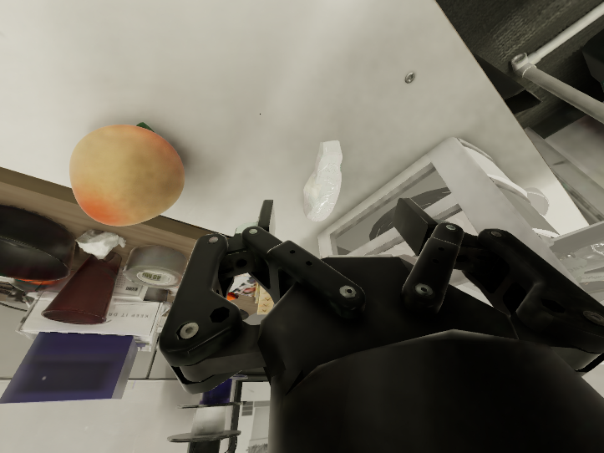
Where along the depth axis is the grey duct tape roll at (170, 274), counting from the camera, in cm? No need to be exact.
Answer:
46 cm
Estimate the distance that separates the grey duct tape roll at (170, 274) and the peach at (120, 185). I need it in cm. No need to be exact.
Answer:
37 cm
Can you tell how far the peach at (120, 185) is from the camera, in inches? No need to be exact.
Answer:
6 in
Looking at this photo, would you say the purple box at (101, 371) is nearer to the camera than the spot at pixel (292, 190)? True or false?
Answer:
false
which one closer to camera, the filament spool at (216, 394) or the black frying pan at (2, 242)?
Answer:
the black frying pan
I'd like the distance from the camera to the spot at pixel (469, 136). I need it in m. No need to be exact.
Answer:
0.21 m
